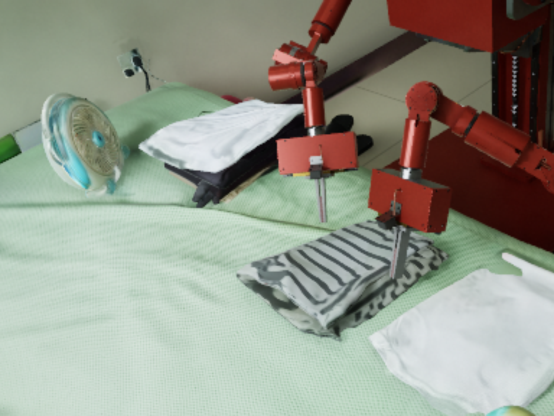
[INFO] the white folded garment at (192, 145) depth from viewpoint: 148 cm
[INFO] the spot at pixel (468, 159) distance from the spot at pixel (430, 250): 68 cm
[INFO] shallower of the spot at pixel (430, 250) and the spot at pixel (58, 123): the spot at pixel (430, 250)
[INFO] the spot at pixel (492, 168) distance from viewpoint: 169 cm
